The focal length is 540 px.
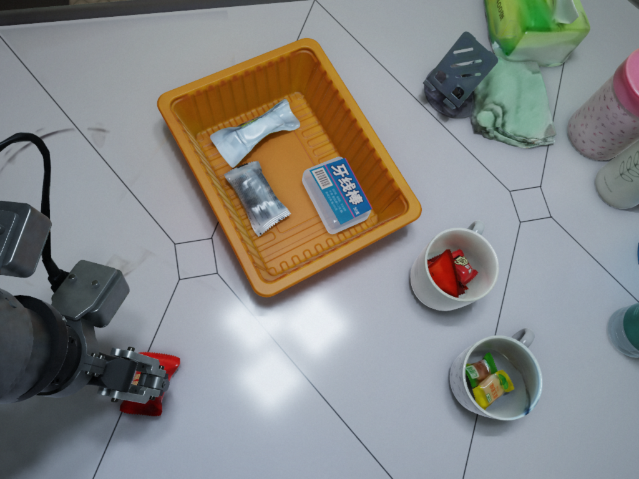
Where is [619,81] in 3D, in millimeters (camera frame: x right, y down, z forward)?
(338, -178, 607)

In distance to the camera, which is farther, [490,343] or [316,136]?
[316,136]

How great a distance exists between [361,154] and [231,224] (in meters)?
0.178

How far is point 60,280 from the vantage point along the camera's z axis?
0.419 m

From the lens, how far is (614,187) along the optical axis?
66.3 centimetres

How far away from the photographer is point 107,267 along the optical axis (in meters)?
0.421

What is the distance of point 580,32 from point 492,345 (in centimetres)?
42.0

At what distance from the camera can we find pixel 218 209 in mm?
568

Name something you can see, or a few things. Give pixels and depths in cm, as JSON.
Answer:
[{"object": "grey snack packet", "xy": [272, 210], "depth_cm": 62.4}, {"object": "silver snack pouch", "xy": [224, 139], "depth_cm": 65.3}, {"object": "grey phone stand", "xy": [446, 88], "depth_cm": 67.3}, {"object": "box", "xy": [324, 186], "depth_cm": 62.1}, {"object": "green cloth", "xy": [527, 115], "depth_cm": 70.1}]

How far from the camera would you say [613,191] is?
66.7 cm

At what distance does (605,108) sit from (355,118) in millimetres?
298

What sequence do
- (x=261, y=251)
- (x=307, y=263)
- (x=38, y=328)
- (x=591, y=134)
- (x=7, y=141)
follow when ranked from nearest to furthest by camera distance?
(x=7, y=141) → (x=38, y=328) → (x=307, y=263) → (x=261, y=251) → (x=591, y=134)

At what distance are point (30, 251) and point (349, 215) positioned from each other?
0.354m

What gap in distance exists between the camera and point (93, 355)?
38.9cm

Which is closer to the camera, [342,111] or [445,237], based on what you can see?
[445,237]

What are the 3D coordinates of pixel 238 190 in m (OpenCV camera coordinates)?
(-0.094, -0.057, 0.627)

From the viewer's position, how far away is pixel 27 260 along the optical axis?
32.9 centimetres

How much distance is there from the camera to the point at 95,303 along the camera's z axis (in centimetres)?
40.2
